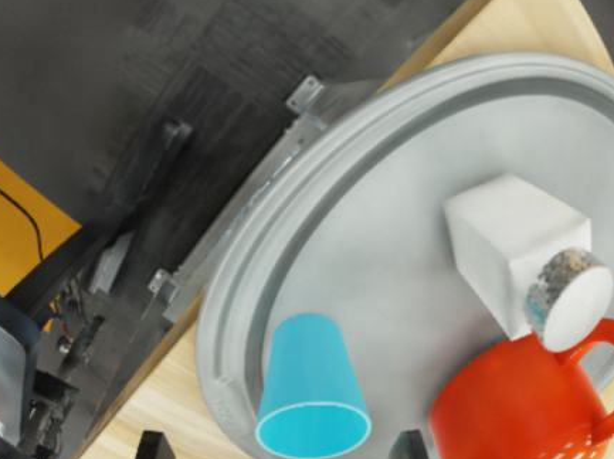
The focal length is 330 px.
[INFO] 3D distance between pixel [529, 179] and the orange teapot located at [501, 449] (mm): 123
[INFO] the orange teapot located at [501, 449] depth estimate (mm): 111
[INFO] the blue plastic cup located at [299, 393] vs pixel [529, 179] nearer: blue plastic cup located at [299, 393]
[INFO] point-to-point distance pixel [356, 153]–the blue plastic cup located at [299, 393] (mm): 80
[INFO] measured depth of pixel [600, 111] (mm): 108
